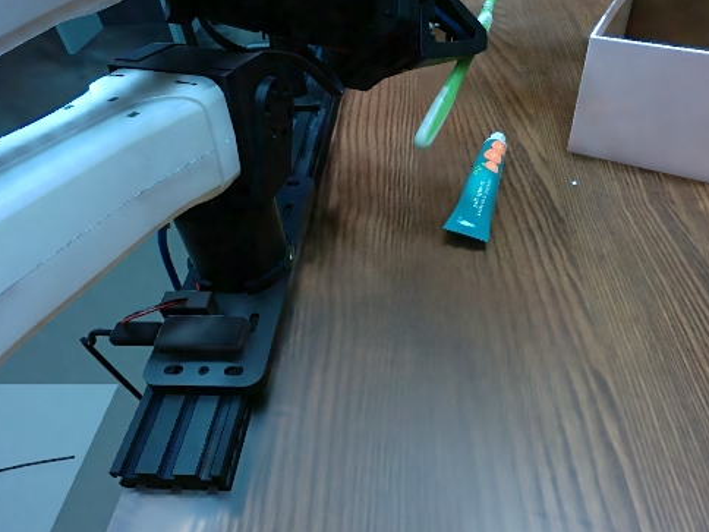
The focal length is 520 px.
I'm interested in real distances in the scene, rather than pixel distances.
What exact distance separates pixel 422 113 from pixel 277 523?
419 mm

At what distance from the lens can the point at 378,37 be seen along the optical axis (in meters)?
0.300

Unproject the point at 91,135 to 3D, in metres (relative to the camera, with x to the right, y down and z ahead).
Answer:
(-0.100, -0.049, 0.206)

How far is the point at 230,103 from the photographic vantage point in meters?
0.258

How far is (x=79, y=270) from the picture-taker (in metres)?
0.200

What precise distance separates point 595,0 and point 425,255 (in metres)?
0.581

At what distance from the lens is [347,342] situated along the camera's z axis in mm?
340

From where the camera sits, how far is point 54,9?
0.173 m

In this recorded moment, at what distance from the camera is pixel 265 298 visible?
334mm

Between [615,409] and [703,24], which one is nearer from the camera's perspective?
[615,409]

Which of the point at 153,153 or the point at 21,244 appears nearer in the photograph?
the point at 21,244

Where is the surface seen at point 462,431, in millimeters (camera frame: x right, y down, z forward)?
(61, 93, 286)

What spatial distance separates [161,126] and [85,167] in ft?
0.139

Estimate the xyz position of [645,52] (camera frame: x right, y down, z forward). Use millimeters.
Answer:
(220, -161, 383)

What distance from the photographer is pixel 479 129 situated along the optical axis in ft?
1.678

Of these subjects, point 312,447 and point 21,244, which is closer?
point 21,244

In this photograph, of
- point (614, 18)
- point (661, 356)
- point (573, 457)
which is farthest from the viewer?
point (614, 18)

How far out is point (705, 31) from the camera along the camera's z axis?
1.646 ft

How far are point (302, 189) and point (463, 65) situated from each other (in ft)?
0.498

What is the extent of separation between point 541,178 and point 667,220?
4.16 inches

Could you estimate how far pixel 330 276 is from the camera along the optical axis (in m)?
0.386

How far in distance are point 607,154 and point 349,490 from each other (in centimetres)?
36.0

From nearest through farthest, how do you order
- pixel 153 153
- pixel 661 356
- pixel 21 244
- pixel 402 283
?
pixel 21 244 < pixel 153 153 < pixel 661 356 < pixel 402 283
